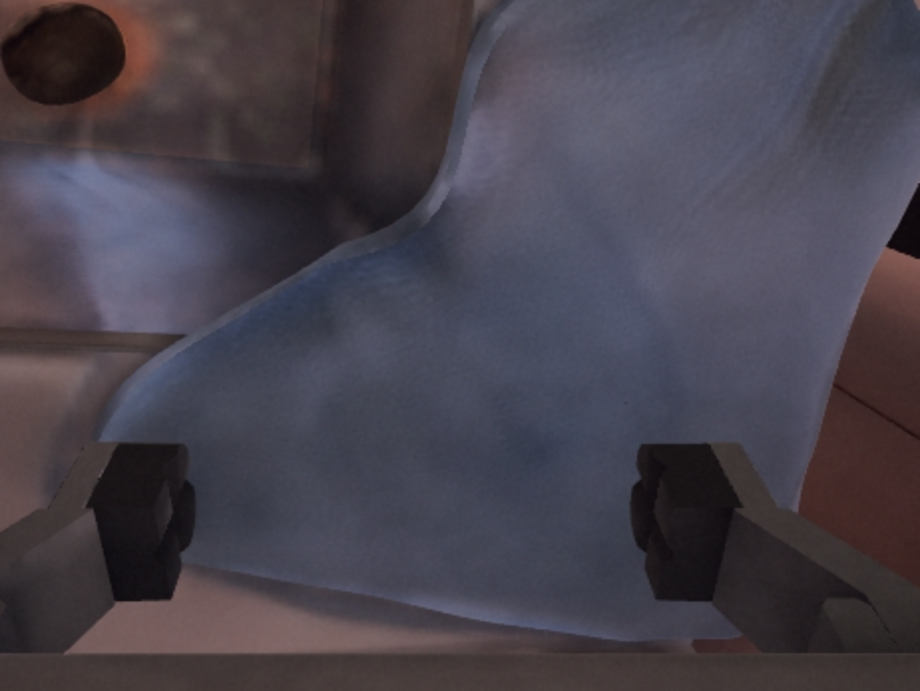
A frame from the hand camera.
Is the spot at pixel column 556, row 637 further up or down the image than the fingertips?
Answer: Down.
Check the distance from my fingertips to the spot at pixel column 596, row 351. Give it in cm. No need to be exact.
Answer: 10cm.
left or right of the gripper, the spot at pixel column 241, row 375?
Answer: Left.
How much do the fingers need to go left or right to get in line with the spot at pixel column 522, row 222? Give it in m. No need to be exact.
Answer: 0.03m to the right.
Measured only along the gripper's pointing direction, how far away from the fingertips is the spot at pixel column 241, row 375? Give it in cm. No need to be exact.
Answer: 7cm.
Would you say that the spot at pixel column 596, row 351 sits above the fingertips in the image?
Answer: Yes.
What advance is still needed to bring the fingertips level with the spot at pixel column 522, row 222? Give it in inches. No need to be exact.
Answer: 3in.
